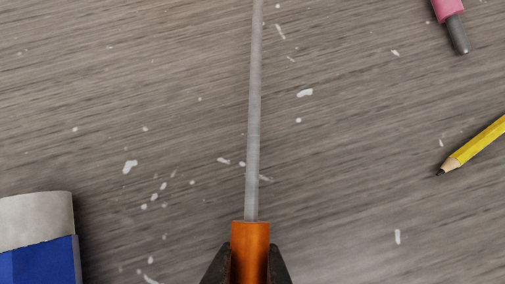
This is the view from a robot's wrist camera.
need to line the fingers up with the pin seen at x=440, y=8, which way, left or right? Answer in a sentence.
Measured against the claw, the pin seen at x=440, y=8 lies right.
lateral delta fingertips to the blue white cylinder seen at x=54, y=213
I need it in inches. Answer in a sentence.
The left-right offset of the blue white cylinder seen at x=54, y=213 with respect to the end effector is 4.3 in to the left.
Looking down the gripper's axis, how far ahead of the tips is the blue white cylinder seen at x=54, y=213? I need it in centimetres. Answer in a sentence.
Moving straight along its axis, the tool tip reaches the level of the blue white cylinder seen at x=54, y=213 after 2.2 cm.
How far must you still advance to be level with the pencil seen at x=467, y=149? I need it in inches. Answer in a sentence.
Ignoring sideways offset, the pencil seen at x=467, y=149 is ahead of the fingertips along the gripper's pointing direction by 2.8 in.
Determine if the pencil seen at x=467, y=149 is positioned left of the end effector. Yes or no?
No
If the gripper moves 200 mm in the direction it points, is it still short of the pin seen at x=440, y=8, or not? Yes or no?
No
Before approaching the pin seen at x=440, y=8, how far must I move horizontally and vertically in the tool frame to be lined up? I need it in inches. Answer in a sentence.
The alignment correction needed for the pin seen at x=440, y=8 in the gripper frame is 5.7 in to the right and 4.1 in up.
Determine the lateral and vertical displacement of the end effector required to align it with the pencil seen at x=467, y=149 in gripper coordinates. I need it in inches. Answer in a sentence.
To line the gripper up with the pencil seen at x=467, y=149 in its own frame, it should move 5.7 in to the right and 0.6 in up.
